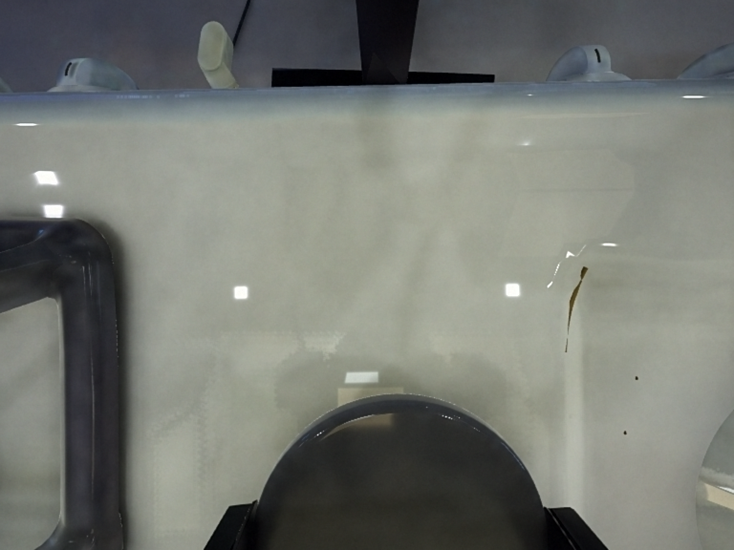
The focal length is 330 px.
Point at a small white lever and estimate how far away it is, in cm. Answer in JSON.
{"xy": [219, 66], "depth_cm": 21.4}
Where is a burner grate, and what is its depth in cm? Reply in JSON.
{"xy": [89, 520], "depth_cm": 10.9}
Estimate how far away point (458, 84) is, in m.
0.116
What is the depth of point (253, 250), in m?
0.118
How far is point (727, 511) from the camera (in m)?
0.124
